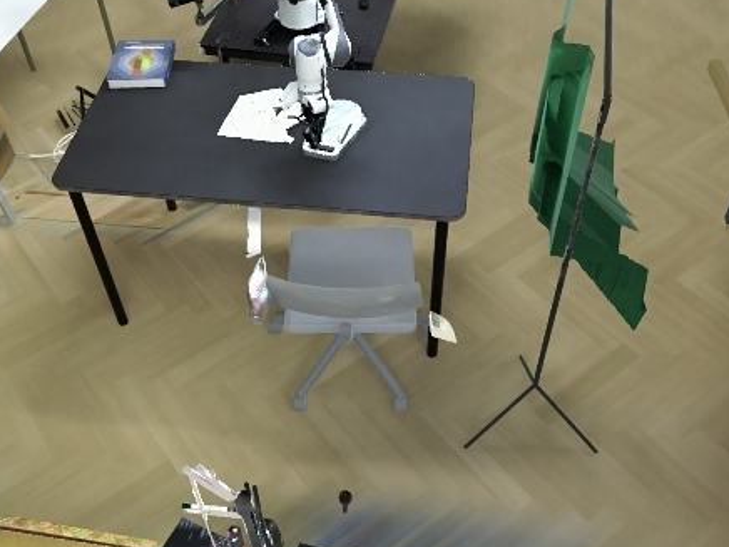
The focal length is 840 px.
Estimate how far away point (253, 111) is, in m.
2.828
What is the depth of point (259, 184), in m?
2.602
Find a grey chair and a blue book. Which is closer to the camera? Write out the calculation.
Grey chair: at (403, 296), depth ~ 234.6 cm
Blue book: at (137, 69), depth ~ 295.3 cm
Comparison: 234.6 < 295.3
Closer: grey chair
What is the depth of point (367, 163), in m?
2.648
